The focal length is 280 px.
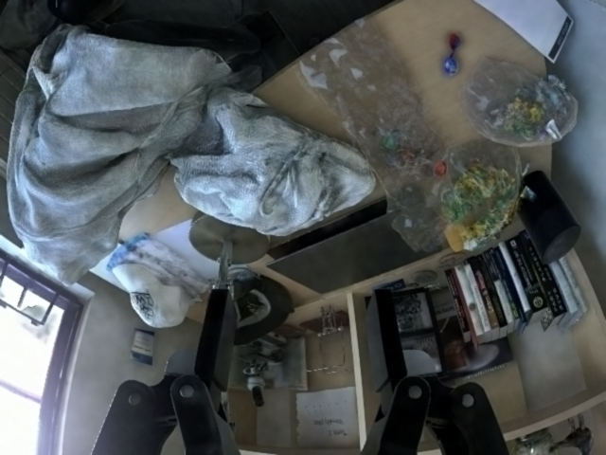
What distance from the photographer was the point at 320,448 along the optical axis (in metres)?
0.76

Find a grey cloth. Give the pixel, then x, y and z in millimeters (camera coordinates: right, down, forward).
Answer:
(282,186), at (-27, -54, 368)

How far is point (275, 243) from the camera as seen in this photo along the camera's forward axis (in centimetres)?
62.5

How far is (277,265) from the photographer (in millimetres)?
610

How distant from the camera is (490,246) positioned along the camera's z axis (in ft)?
2.09

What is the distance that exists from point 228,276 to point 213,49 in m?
0.58

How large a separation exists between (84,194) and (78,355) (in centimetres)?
80.7

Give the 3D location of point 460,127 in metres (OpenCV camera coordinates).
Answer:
(0.258, -0.164, 0.396)

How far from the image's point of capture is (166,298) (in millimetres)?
704

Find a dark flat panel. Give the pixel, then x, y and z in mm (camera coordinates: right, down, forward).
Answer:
(353,241), at (100, 27, 552)

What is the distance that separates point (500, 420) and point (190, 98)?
103.0 cm

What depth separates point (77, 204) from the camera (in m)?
0.25

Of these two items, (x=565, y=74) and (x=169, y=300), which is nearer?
(x=565, y=74)

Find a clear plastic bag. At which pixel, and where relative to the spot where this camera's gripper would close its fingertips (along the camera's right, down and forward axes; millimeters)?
(359, 96), offset (75, -202, 223)

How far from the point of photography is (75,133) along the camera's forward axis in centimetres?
19.6

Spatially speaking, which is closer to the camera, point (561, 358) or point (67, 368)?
point (561, 358)

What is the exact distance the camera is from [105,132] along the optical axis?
0.732ft

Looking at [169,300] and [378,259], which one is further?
[169,300]

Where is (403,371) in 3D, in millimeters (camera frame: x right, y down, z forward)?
(33, 47, 81)

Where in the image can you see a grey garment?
(115, 144)

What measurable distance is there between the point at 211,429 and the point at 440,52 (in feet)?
1.44
